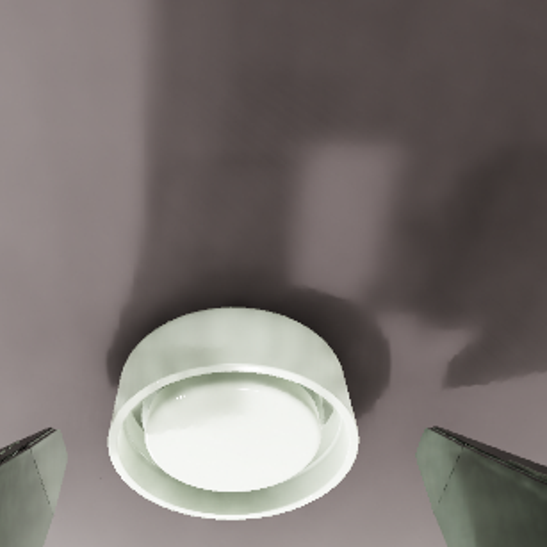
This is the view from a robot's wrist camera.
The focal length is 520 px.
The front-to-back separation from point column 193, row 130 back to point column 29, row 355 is 1.3 inches.
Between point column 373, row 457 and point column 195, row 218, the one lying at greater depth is point column 373, row 457.
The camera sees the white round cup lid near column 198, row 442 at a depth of 5.1 inches.
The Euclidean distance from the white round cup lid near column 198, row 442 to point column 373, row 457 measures 2.5 inches.
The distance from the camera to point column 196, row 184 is 4.2 inches.
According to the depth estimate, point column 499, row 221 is 4.7 inches from the camera.
